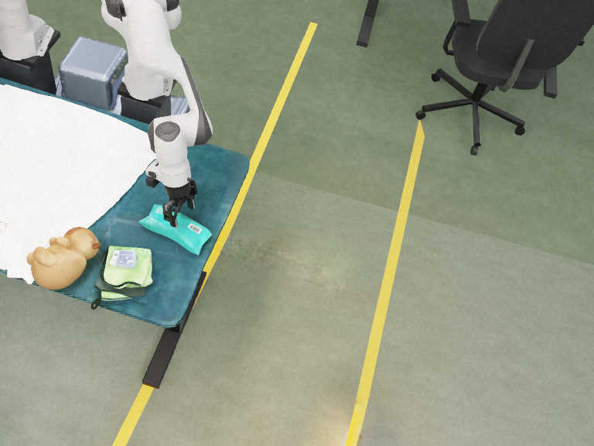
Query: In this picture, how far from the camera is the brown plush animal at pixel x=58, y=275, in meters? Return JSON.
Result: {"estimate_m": 1.83}
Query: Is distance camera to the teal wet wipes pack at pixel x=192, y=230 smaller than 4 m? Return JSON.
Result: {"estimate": true}
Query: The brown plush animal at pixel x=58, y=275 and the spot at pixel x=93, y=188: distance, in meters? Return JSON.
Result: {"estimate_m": 0.40}
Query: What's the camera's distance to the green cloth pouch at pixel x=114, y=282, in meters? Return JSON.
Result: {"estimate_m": 1.93}
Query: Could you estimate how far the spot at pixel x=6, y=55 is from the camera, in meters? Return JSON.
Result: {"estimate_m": 2.39}
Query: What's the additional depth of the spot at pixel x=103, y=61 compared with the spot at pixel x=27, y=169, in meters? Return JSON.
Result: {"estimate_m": 0.34}
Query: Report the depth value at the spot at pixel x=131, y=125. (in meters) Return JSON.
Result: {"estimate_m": 2.31}
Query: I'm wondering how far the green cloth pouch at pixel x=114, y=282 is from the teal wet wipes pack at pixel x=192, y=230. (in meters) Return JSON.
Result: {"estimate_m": 0.29}
